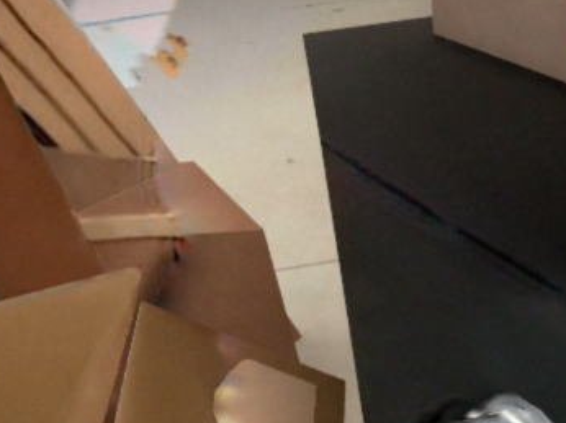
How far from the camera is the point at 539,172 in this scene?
341 mm

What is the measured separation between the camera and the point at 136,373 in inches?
17.10

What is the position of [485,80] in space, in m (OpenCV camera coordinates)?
(0.160, -0.102, 0.470)

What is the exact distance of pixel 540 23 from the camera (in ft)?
1.435

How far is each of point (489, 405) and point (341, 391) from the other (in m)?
0.288

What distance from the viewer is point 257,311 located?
41.20 inches

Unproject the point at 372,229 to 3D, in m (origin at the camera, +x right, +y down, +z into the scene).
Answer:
(0.049, 0.010, 0.323)

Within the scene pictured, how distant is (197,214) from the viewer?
1.029 m

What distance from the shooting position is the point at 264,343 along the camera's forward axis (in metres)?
1.087

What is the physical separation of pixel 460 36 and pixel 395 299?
0.342 metres

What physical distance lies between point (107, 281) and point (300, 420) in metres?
0.214

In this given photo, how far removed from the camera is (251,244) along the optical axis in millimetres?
971

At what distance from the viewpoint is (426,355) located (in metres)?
0.236

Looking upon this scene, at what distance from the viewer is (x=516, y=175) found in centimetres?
34.2

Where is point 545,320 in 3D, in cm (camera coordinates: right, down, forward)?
(11.2, 4.6, 23.7)
